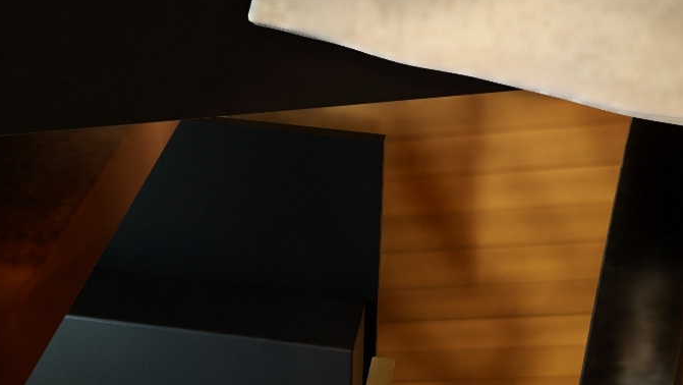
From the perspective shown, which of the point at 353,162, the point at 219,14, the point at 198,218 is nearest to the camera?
the point at 219,14

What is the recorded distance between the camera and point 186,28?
343mm

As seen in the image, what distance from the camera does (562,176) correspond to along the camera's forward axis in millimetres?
1238

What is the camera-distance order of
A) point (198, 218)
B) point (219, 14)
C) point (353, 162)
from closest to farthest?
point (219, 14) < point (353, 162) < point (198, 218)

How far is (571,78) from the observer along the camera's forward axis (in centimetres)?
30.7

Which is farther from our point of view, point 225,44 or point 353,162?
point 353,162

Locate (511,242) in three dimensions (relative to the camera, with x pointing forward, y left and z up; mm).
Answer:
(1307, -214, -63)

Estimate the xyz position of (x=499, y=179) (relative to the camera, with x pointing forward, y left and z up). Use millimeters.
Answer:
(1256, -191, 15)

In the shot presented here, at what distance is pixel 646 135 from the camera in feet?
1.36

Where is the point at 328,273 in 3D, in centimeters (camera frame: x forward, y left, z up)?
(125.8, 1.6, -9.7)

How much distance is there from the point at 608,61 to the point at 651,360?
0.306ft

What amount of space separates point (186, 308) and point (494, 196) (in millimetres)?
395

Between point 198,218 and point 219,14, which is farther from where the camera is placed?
point 198,218

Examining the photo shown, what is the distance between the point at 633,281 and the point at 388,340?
1.10 m

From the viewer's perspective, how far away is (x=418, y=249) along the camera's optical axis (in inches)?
52.73

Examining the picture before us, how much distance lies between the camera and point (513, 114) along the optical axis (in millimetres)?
1202

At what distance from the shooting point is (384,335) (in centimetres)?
143.7

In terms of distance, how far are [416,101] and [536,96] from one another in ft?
0.46

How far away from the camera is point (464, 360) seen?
1.44 meters

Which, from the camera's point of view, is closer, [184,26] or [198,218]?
[184,26]

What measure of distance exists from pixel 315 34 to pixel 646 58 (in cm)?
9.9

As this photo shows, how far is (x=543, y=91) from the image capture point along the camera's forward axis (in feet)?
1.03

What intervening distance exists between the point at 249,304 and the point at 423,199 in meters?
0.25
